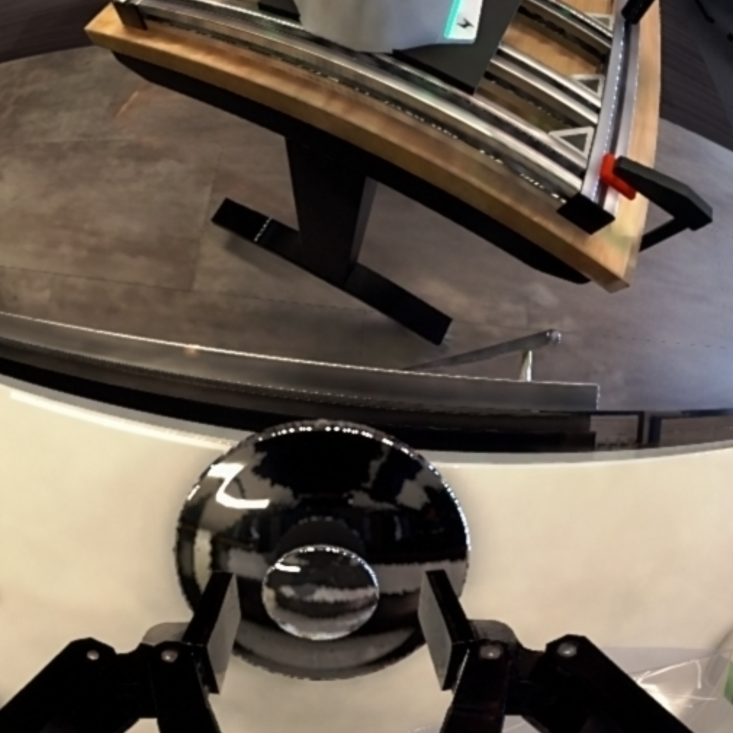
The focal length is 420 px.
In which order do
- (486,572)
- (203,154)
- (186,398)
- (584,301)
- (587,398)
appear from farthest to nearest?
(584,301)
(203,154)
(587,398)
(186,398)
(486,572)

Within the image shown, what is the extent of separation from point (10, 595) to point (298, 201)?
555 millimetres

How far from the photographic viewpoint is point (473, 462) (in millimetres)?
192

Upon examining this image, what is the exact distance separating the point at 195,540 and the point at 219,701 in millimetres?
110

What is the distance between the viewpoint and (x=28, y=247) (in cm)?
95.9

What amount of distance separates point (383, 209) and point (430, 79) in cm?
83.8

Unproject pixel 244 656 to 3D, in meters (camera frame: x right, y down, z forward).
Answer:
(-0.050, 0.137, 0.157)

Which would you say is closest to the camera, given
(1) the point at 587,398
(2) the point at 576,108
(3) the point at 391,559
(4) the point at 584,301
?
(3) the point at 391,559

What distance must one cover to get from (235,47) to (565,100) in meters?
0.29

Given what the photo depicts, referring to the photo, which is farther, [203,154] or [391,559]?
[203,154]

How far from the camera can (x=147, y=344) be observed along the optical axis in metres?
0.22

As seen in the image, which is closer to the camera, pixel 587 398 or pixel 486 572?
pixel 486 572

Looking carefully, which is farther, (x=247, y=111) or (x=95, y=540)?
(x=247, y=111)

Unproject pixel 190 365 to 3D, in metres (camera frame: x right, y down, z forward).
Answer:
(-0.100, 0.001, 0.226)

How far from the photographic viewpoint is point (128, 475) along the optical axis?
17.1cm

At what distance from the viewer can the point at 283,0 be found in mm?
243

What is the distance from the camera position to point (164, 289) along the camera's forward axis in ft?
3.29

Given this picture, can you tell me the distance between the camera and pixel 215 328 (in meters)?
1.01

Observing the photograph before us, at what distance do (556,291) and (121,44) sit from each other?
45.64 inches

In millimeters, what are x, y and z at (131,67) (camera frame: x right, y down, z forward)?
(-269, -337, 338)

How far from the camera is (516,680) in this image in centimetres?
7.9

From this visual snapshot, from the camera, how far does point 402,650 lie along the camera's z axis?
164mm

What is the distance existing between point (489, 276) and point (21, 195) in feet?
4.96
